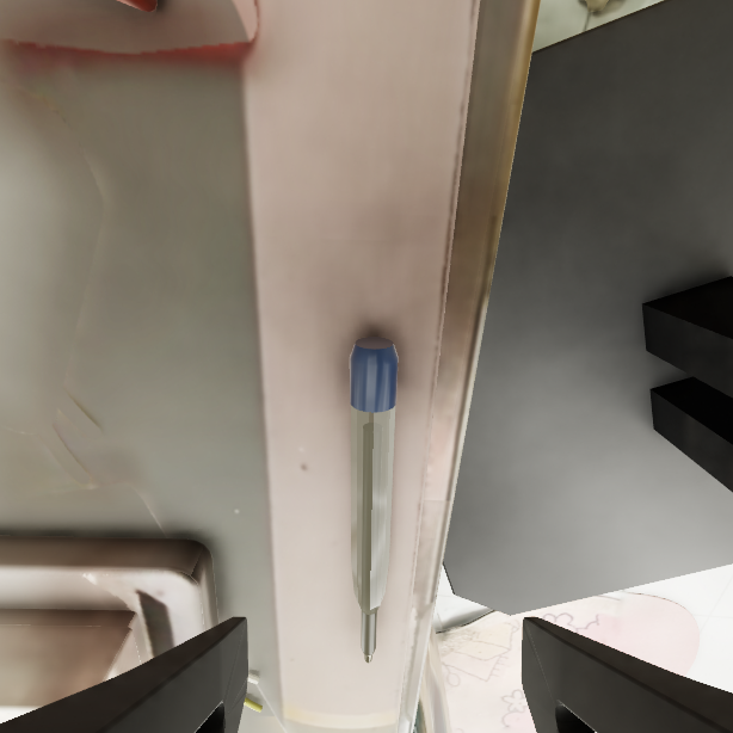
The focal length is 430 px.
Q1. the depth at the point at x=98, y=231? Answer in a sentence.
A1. That's 107 mm.

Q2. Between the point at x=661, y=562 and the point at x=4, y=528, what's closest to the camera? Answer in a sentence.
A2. The point at x=4, y=528 is nearer.

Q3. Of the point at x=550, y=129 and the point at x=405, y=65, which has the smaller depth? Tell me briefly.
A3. The point at x=405, y=65.

